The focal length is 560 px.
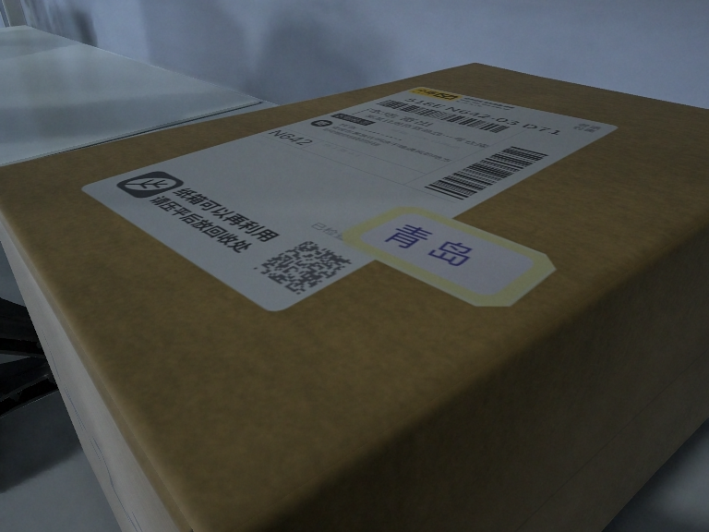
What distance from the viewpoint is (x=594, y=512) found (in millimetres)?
150

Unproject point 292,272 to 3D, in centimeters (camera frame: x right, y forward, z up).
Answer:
(-1.1, 9.7, -0.1)

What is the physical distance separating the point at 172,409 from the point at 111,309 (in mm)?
27

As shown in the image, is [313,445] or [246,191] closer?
[313,445]

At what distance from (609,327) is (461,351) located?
38 millimetres

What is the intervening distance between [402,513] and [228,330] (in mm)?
36

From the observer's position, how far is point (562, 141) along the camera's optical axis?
0.506ft

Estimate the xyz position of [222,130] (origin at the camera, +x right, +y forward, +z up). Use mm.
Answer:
(-40, 167, 40)

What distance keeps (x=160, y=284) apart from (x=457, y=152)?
0.09m

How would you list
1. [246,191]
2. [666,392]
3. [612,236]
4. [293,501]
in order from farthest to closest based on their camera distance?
[666,392] → [246,191] → [612,236] → [293,501]

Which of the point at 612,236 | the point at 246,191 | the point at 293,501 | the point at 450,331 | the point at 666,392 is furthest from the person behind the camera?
the point at 666,392

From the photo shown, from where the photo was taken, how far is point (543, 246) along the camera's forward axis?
4.08 inches

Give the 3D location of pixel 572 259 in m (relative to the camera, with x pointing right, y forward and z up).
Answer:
(0.039, 0.099, 0.001)

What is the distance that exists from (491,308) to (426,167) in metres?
0.06

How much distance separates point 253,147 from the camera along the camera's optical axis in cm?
15.4

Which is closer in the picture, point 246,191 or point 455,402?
point 455,402

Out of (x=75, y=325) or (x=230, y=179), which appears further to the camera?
(x=230, y=179)

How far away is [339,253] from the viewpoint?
0.337ft

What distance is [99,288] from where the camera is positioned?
94 millimetres

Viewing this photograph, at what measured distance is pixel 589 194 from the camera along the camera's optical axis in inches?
4.86

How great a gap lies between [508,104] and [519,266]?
10.7 centimetres

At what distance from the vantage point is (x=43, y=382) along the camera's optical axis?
191mm

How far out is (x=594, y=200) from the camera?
0.395 ft
